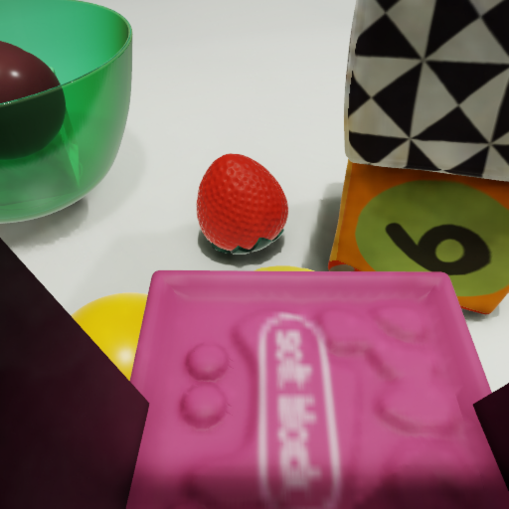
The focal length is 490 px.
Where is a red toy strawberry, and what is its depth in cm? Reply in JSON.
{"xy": [242, 217], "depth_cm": 22.6}
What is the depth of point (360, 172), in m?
0.196
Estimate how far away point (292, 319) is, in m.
0.082
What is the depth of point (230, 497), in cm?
6.2
